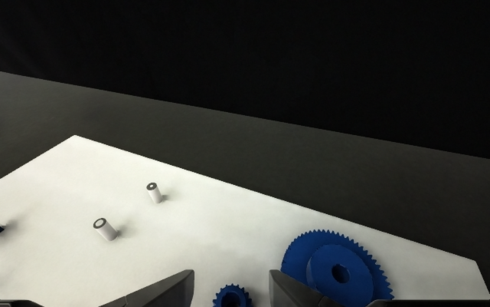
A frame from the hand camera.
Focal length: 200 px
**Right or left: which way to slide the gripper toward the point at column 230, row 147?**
left

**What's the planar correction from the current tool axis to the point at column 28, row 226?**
left 15.9 centimetres, up 1.1 centimetres

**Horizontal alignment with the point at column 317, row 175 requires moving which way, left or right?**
right

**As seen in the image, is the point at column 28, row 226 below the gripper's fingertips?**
no

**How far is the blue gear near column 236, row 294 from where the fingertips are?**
2.1 centimetres

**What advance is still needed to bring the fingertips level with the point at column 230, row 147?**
13.0 centimetres

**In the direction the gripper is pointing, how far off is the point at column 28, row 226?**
6.1 centimetres

